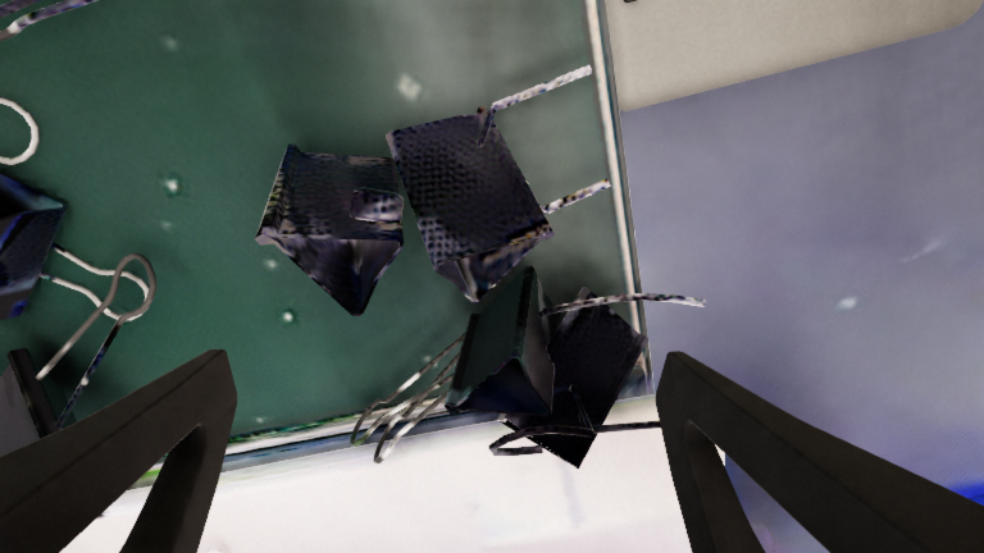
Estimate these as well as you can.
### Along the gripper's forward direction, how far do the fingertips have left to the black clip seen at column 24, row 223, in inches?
~2.8in

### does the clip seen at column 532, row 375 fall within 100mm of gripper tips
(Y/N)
Y

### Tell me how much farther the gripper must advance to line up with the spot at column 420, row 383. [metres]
~0.081m

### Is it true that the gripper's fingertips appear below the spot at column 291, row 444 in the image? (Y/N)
N

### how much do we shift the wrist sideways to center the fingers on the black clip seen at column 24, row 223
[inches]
left: 5.0in

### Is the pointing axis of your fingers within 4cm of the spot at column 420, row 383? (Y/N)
N

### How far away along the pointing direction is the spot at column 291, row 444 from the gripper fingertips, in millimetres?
~79mm

